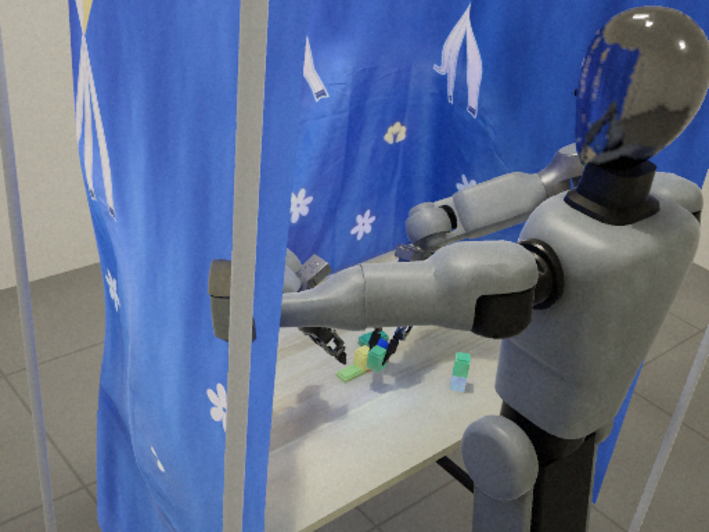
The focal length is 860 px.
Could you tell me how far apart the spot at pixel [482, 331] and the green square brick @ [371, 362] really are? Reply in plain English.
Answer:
The distance of the spot at pixel [482, 331] from the green square brick @ [371, 362] is about 25.1 inches.
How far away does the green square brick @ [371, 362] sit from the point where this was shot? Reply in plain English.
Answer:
The green square brick @ [371, 362] lies at roughly 69.9 inches from the camera.
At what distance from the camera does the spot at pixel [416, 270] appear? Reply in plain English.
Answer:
From the viewpoint of this photo, the spot at pixel [416, 270] is 44.9 inches away.
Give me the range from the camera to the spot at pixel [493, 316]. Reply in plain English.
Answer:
The z-distance from the camera to the spot at pixel [493, 316] is 45.1 inches.
